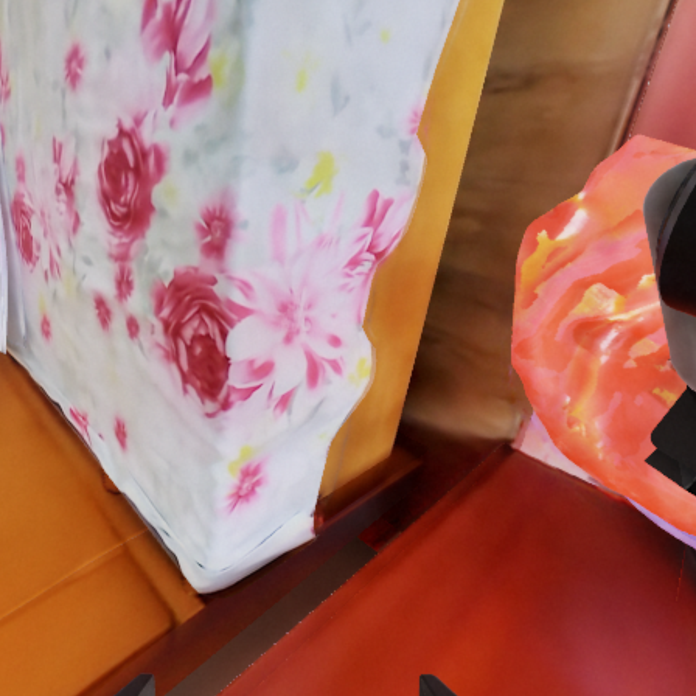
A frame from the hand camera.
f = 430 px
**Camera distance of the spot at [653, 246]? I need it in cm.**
14.3

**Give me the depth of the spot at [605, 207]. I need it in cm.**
34.4

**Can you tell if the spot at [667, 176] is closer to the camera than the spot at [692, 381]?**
yes

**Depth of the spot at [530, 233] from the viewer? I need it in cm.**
38.0

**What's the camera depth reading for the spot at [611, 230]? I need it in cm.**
34.1

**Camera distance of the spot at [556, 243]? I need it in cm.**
35.3

